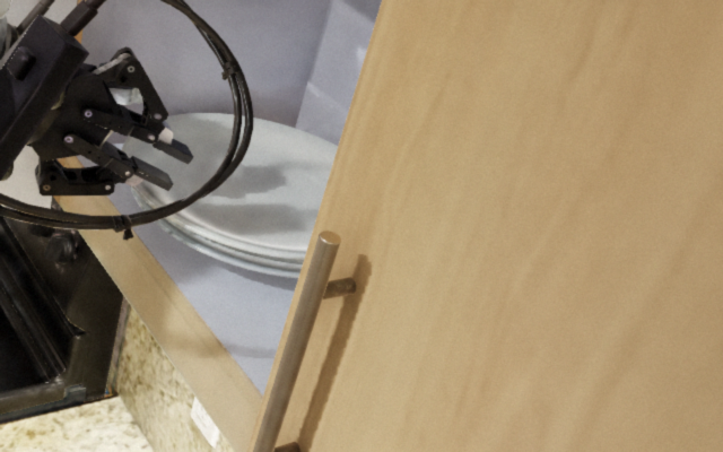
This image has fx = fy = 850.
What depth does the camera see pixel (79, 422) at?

~1.40 metres.

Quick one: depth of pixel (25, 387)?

~1.35 metres.

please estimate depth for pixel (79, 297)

~1.31 metres.

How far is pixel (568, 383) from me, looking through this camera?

~0.37 metres.

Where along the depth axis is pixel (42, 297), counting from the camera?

~1.43 metres.

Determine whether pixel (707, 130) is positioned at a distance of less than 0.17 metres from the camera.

No.

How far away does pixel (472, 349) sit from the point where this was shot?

~0.41 metres.

